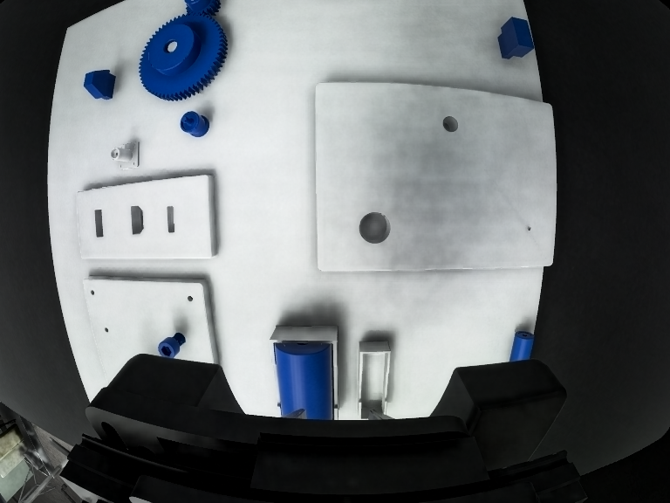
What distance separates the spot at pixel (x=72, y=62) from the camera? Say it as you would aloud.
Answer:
one hundred sixty-one millimetres
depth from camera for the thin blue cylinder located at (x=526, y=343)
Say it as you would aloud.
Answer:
one hundred seventy-five millimetres
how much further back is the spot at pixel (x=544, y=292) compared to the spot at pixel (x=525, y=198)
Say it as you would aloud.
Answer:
thirty millimetres
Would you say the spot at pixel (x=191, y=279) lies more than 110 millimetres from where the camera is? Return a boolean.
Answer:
true
